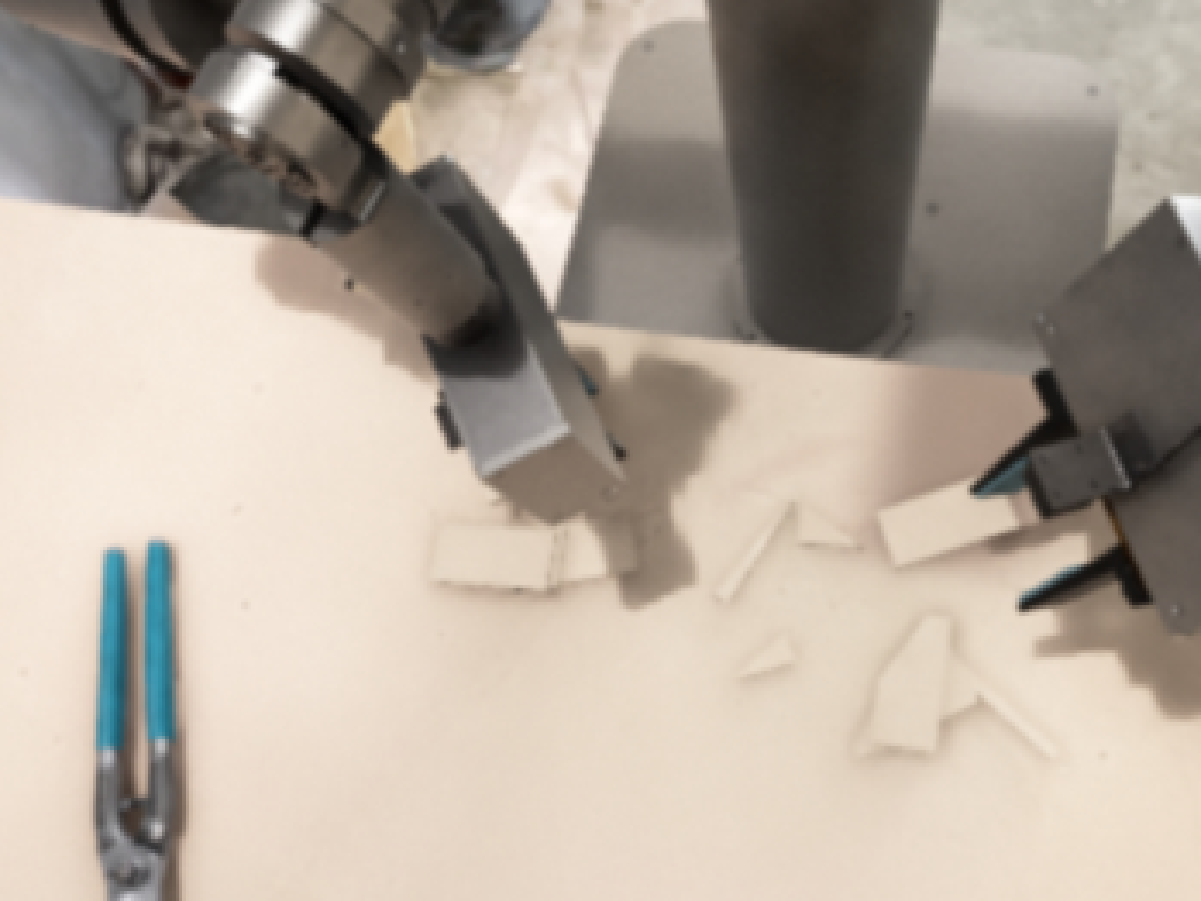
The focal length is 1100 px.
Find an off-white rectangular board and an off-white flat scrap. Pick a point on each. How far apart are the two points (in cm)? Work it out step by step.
Off-white rectangular board: pixel (490, 545), depth ~ 64.5 cm
Off-white flat scrap: pixel (906, 717), depth ~ 58.8 cm
Gap in the image plane ~ 25.4 cm
Depth gap = 64.5 - 58.8 = 5.7 cm
Total distance = sqrt(gap in the image plane**2 + depth gap**2) = sqrt(25.4**2 + 5.7**2) = 26.0 cm
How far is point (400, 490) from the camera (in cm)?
66.8
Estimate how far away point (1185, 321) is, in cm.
41.8
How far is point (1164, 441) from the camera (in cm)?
43.3
